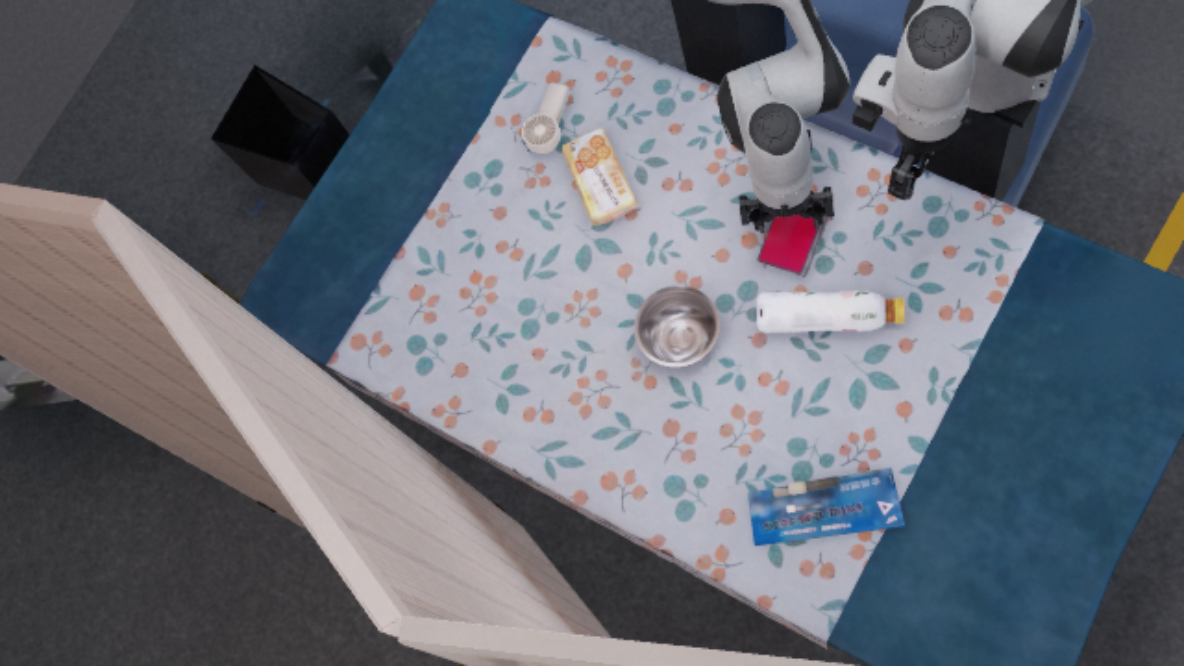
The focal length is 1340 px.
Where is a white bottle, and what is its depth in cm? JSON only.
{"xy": [779, 306], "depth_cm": 200.7}
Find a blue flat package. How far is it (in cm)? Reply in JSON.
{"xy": [844, 504], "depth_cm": 195.3}
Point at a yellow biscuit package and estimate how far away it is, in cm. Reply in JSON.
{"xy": [615, 197], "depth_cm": 215.6}
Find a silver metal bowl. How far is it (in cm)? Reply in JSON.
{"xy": [672, 339], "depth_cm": 208.5}
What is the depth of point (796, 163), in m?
1.80
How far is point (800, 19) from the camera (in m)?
1.76
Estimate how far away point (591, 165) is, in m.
2.18
